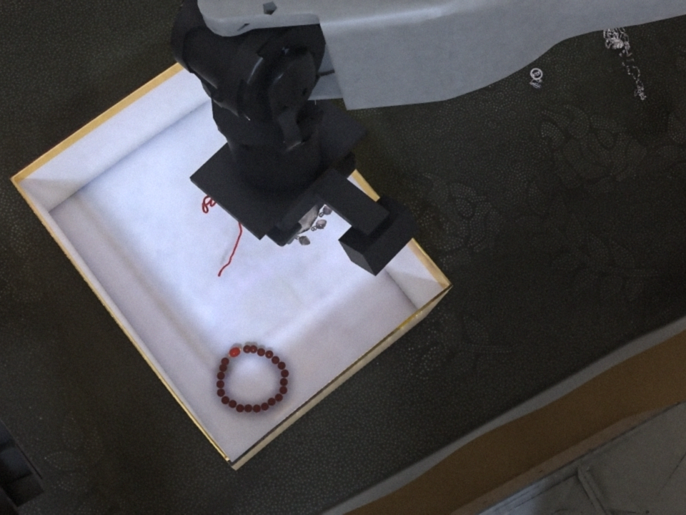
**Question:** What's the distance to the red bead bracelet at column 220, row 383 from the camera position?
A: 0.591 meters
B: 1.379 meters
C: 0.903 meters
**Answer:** C: 0.903 meters

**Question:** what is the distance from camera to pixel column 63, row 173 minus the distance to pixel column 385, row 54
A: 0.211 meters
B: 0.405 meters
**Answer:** B: 0.405 meters

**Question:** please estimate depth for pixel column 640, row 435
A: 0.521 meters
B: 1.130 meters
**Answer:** B: 1.130 meters

